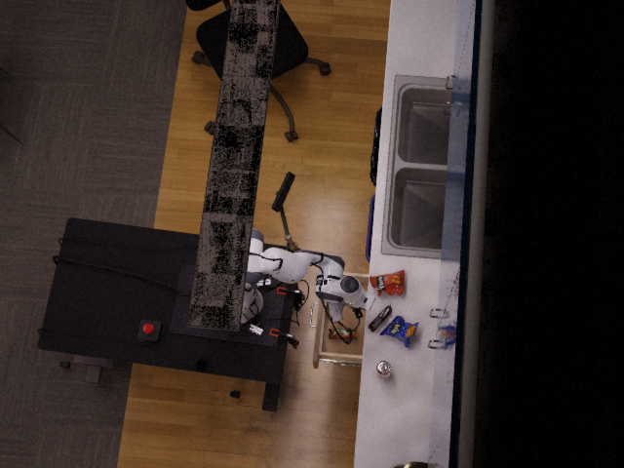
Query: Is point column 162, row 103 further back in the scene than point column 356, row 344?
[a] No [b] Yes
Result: b
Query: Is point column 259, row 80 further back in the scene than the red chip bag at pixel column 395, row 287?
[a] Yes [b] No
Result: b
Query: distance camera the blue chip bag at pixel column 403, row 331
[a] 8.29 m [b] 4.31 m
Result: b
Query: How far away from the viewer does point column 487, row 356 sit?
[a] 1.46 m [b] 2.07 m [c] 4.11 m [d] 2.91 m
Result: d
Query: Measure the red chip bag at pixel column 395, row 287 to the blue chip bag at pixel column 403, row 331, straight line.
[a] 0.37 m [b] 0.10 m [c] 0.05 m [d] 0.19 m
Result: d
